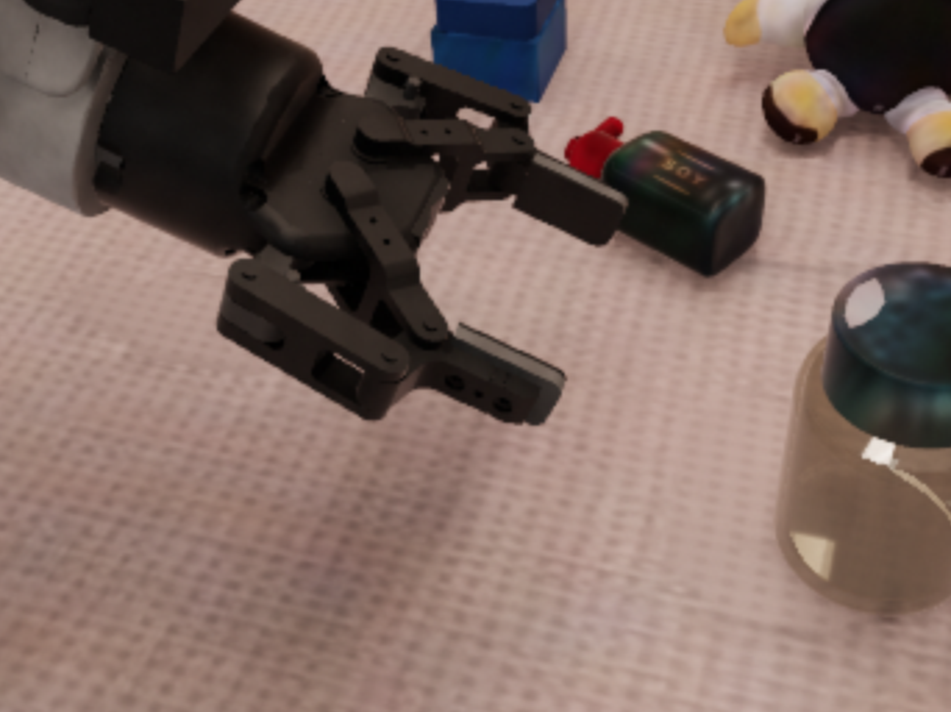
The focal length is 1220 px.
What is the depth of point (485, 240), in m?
0.609
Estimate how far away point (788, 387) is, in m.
0.525
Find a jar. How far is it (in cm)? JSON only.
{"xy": [913, 507], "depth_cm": 39.4}
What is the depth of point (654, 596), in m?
0.453
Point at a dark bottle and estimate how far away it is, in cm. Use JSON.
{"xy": [668, 176], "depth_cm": 56.5}
